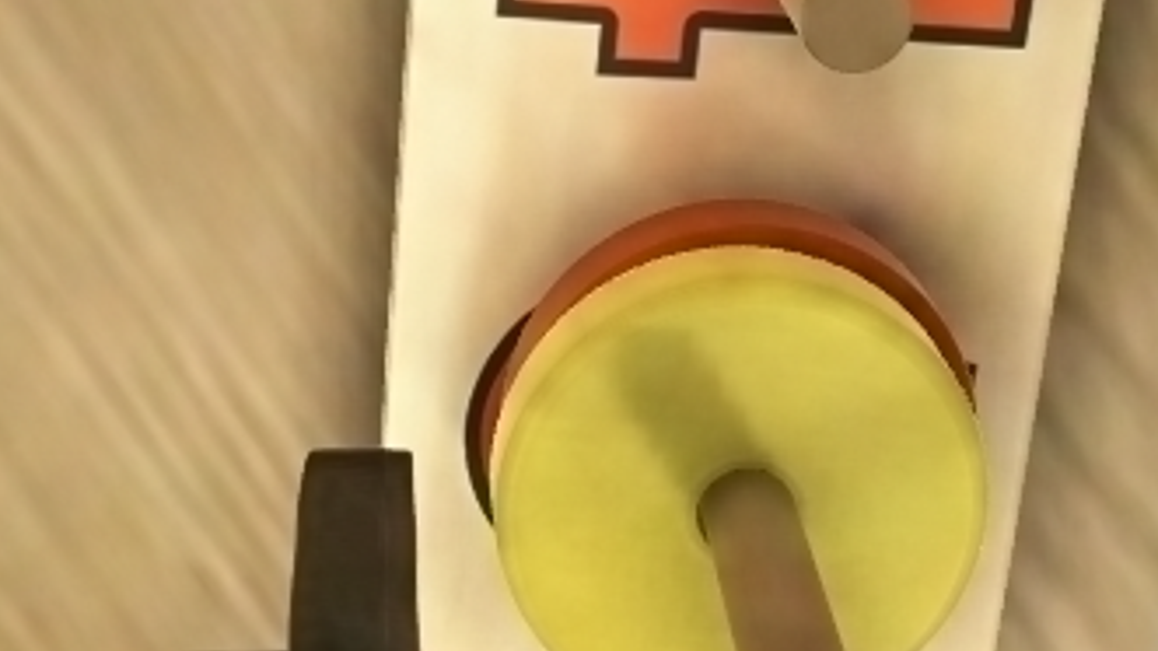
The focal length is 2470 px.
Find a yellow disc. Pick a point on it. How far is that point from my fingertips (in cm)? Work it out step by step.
Where the fingertips would meet: at (777, 574), depth ≈ 17.1 cm
Yellow disc: at (806, 400), depth ≈ 18.0 cm
Forward = object depth - fingertip depth = 18.0 - 17.1 = 0.9 cm
Right of the fingertips ≈ 0.3 cm
Down from the fingertips ≈ -1.2 cm
Straight-line distance = √(forward² + right² + down²) = √(0.9² + 0.3² + (-1.2)²) = 1.5 cm
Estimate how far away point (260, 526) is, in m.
0.22
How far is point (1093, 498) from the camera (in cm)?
21.9
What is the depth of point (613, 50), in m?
0.19
